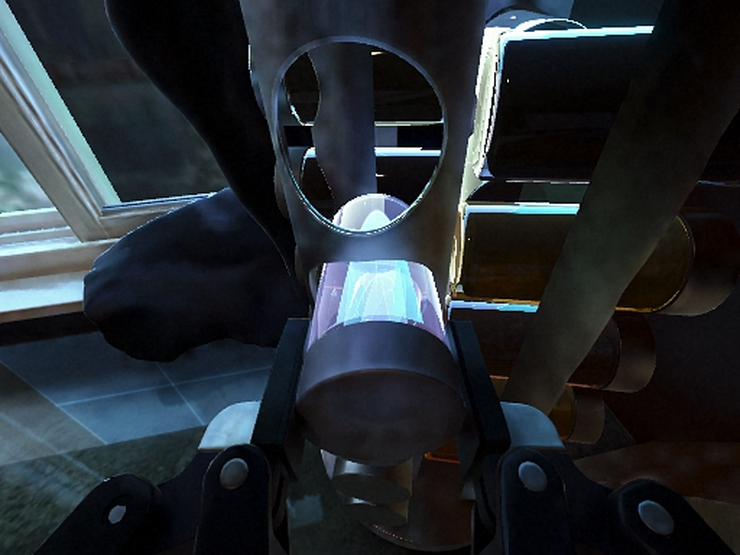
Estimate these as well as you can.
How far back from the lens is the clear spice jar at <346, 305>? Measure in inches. 3.4 inches.
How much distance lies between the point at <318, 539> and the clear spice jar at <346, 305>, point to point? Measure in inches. 10.3 inches.
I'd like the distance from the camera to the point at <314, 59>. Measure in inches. 5.4 inches.
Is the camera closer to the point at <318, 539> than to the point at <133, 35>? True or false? False.
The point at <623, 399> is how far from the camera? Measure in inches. 12.2 inches.
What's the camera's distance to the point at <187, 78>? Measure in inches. 8.1 inches.
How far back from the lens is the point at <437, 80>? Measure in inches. 2.9 inches.
